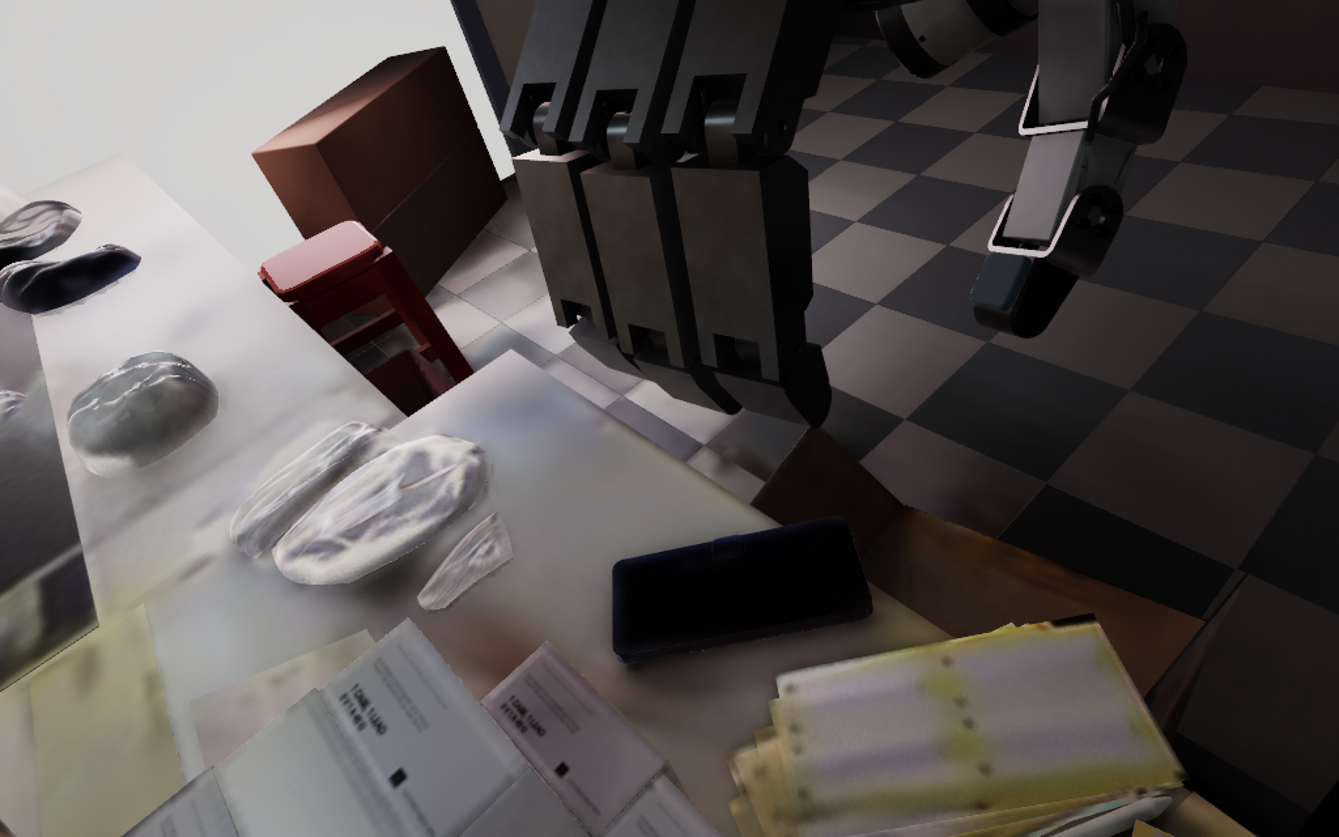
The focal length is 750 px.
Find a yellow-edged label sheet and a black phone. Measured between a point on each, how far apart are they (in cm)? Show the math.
Yellow-edged label sheet: pixel (919, 736), depth ≈ 41.1 cm
Black phone: pixel (804, 559), depth ≈ 50.6 cm
Gap across the image ≈ 9.2 cm
Depth gap = 50.6 - 41.1 = 9.5 cm
Straight-line distance = √(gap across the image² + depth gap²) = √(9.2² + 9.5²) = 13.2 cm
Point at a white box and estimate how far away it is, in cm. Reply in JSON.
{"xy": [421, 761], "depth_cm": 28.5}
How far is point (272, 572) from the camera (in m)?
0.646
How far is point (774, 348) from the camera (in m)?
0.199
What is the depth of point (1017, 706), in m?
0.410
